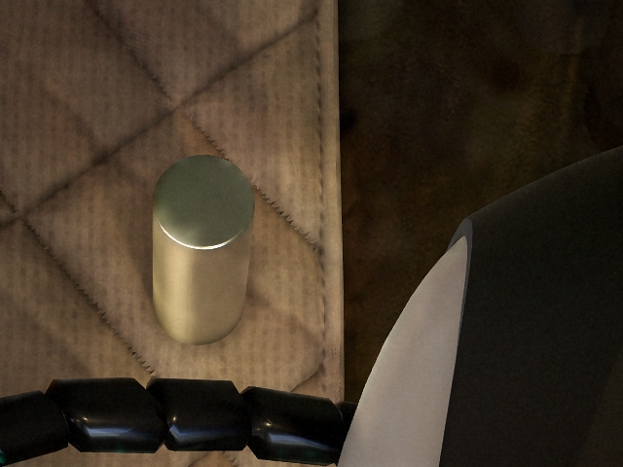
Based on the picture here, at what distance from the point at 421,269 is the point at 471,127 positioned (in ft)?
0.147

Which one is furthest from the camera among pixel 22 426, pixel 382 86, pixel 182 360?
pixel 382 86

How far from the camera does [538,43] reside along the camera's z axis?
69.8 cm

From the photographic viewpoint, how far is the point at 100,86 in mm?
676

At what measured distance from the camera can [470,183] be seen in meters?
0.682

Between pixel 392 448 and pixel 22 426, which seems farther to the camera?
pixel 22 426

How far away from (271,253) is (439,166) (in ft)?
0.187

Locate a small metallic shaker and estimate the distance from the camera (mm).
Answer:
[201,235], 582 mm

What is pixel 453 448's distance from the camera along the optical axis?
252mm

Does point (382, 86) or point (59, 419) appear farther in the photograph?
point (382, 86)

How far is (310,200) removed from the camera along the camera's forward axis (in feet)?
2.194

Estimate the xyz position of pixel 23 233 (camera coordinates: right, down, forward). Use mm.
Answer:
(-77, 0, 661)

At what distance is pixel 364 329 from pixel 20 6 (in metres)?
0.131

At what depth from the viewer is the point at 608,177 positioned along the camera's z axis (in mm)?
272

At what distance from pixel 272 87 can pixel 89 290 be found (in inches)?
3.03

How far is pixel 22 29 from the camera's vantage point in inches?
26.81

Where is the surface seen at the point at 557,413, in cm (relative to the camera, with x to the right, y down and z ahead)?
(2.4, 1.8, 24.5)

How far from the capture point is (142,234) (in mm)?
661
